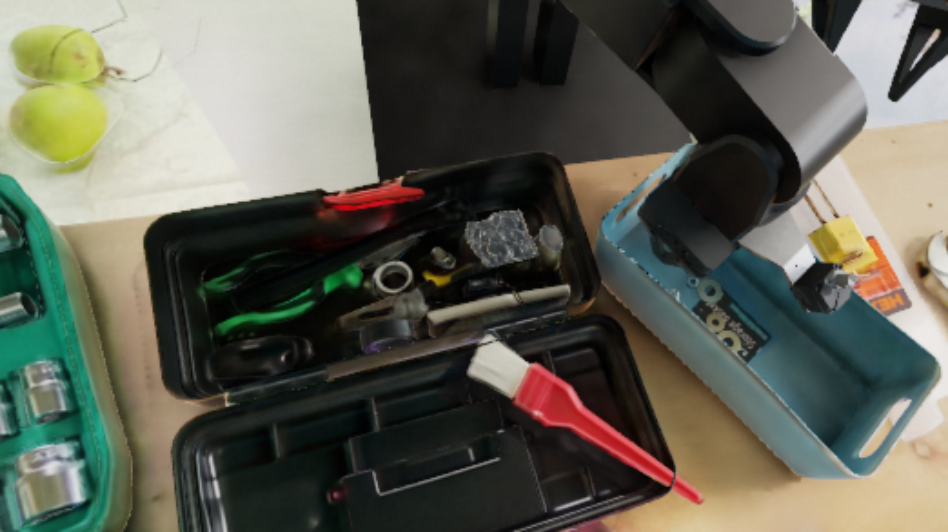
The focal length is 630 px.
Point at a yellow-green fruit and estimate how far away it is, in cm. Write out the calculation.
Position in the image: (86, 117)
Edges: (65, 83), (65, 161)
Apparent size = 161 - 83 = 78 px
Real size ≈ 15.6 cm
Distance from the camera = focal length · real size / apparent size = 630 · 15.6 / 78 = 126.0 cm
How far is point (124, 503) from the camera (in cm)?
42.9
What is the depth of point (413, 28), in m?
1.23
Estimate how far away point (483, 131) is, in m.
1.18
